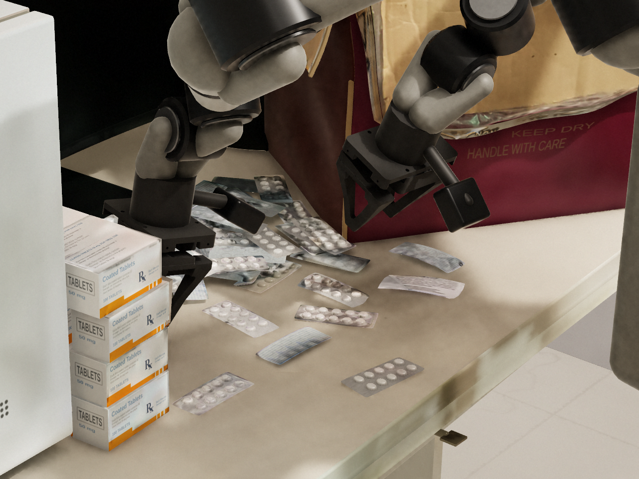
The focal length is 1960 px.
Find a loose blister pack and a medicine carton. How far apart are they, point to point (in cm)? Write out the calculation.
Loose blister pack: pixel (332, 291), depth ≈ 199.7 cm
Medicine carton: pixel (102, 336), depth ≈ 166.7 cm
Offset in the image plane ≈ 20.1 cm
Depth offset = 199.7 - 166.7 = 33.0 cm
Straight-line distance = sqrt(offset in the image plane^2 + depth offset^2) = sqrt(20.1^2 + 33.0^2) = 38.6 cm
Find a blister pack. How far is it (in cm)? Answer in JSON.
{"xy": [272, 239], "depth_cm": 208.2}
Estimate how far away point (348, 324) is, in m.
1.93
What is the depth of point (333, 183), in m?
2.11
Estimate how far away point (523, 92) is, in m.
2.02
